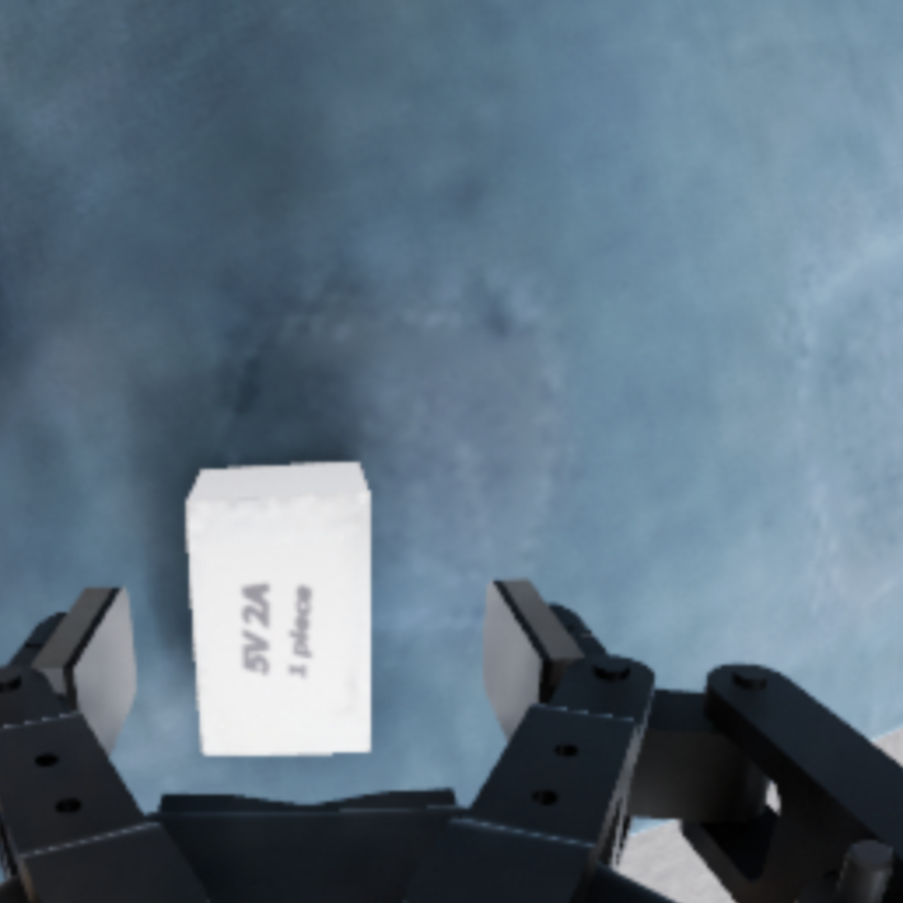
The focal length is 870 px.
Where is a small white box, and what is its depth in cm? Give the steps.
Location: (253, 684)
Opposite edges: (276, 466), (286, 751)
Size in the image = √((286 − 276)² + (751 − 466)²) = 285 px
True size ≈ 6.2 cm
Distance = focal length × true size ÷ size in the image = 870 × 6.2 ÷ 285 = 18.9 cm
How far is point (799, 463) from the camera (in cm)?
20.4
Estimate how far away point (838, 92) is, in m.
0.18
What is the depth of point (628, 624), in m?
0.21
